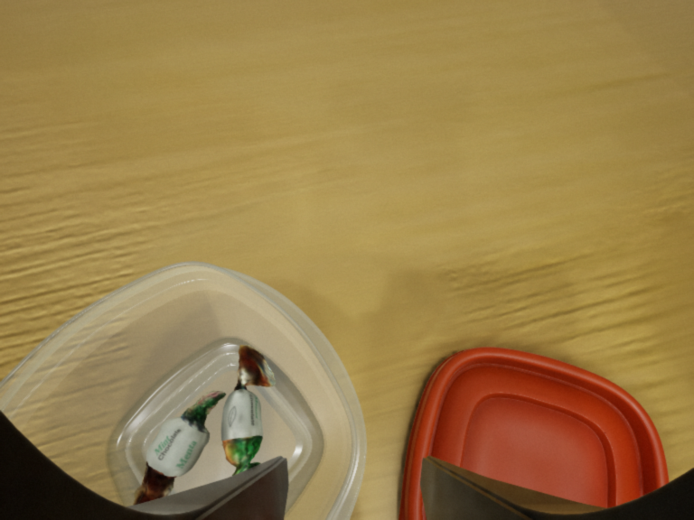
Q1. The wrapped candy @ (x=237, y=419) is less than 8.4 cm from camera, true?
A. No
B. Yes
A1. A.

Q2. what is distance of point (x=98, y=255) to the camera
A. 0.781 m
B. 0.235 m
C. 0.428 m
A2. B.

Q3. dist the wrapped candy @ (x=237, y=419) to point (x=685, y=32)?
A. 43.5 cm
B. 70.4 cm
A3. A.

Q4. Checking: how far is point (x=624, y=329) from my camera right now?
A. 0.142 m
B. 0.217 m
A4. B.

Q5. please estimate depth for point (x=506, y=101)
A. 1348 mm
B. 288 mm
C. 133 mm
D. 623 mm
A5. B.

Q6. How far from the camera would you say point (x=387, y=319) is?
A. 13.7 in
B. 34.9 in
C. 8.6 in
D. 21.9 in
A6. C.

